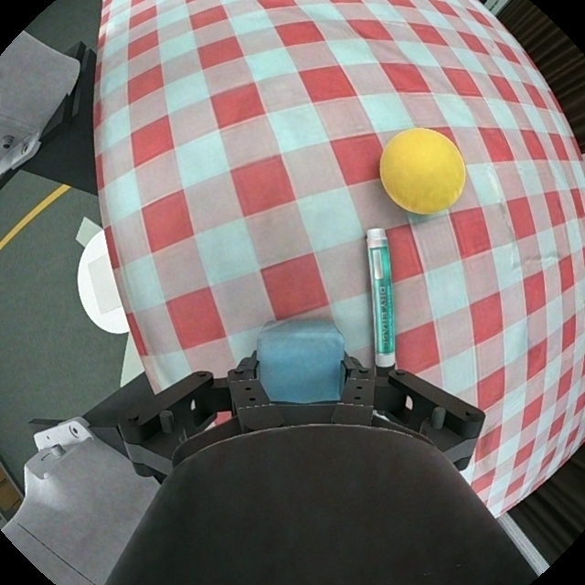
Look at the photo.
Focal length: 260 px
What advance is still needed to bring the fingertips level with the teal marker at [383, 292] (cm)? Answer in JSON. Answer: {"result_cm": 1.3}
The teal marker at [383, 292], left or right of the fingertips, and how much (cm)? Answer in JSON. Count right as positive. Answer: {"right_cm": 5.9}
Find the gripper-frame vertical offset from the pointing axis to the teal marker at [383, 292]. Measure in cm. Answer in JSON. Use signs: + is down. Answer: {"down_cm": -4.8}
